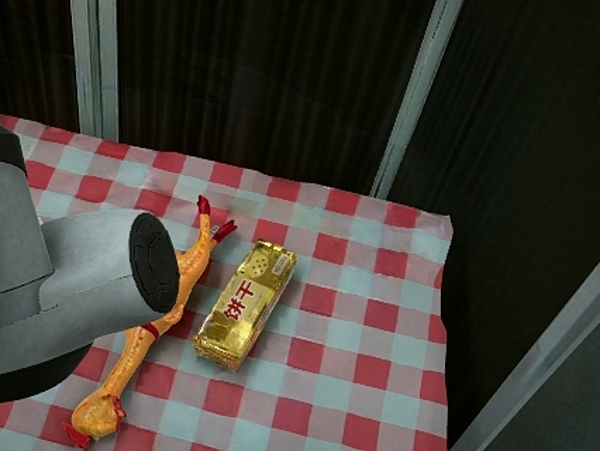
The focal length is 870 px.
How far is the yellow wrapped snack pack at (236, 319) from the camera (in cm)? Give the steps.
True span ≈ 16.6 cm
Endpoints: (211, 360), (282, 246)
Apparent span = √((282 − 211)² + (360 − 246)²) = 134 px
Distance = focal length × true span / apparent span = 870 × 16.6 / 134 = 107.8 cm
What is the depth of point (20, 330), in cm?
51.4
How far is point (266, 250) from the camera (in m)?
1.07
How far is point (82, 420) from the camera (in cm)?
93.3
